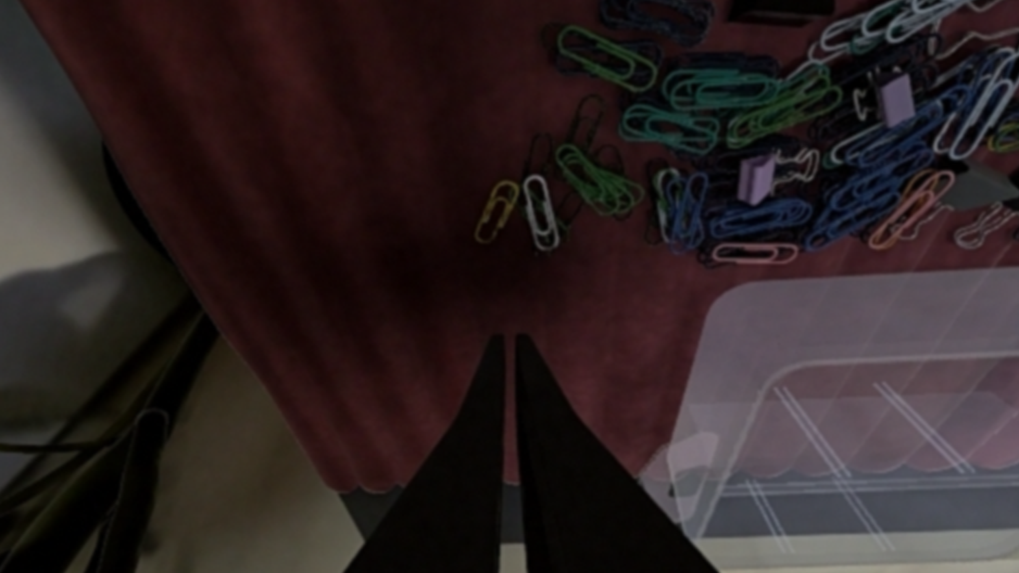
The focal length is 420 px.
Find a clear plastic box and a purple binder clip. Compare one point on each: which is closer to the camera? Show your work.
Clear plastic box: at (916, 431), depth ≈ 17.5 cm
Purple binder clip: at (753, 191), depth ≈ 12.8 cm
Depths: 12.8 < 17.5
Closer: purple binder clip
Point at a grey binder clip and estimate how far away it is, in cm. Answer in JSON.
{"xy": [988, 184], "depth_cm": 13.2}
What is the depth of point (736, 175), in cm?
13.6
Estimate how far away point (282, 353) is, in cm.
19.2
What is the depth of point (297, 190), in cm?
14.5
